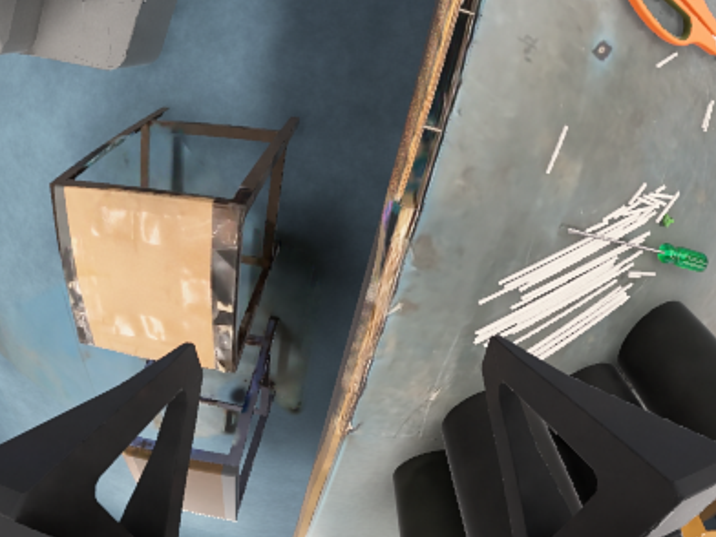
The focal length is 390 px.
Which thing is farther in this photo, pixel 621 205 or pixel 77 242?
pixel 77 242

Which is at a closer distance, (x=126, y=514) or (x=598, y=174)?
(x=126, y=514)

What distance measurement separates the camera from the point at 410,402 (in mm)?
329

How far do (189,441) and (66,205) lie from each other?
55.7cm

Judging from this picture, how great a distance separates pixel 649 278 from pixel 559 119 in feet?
0.58

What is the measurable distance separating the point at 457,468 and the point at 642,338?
205 mm

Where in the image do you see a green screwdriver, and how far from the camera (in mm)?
(698,258), 251 mm

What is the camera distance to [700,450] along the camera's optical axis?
4.3 centimetres

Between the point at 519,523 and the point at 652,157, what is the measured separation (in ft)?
0.88

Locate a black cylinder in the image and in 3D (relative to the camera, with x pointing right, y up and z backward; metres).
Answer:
(684,389), at (0.265, -0.097, -0.229)

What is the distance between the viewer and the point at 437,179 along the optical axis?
22.8 cm

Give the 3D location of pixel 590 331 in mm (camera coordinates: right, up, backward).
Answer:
(206, -55, -302)

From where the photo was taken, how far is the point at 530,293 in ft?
0.89

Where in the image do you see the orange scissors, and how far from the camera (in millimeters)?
(694, 30), 161 millimeters

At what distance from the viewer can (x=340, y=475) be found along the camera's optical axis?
0.39 meters

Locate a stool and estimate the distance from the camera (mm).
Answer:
[181,285], 553 mm

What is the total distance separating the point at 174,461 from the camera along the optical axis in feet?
0.29

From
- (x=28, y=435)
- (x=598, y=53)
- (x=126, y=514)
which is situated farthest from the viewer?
(x=598, y=53)

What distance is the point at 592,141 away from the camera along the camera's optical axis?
0.22 m

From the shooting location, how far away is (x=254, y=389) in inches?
40.50

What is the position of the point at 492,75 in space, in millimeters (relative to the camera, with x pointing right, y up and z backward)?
(77, 110, -196)
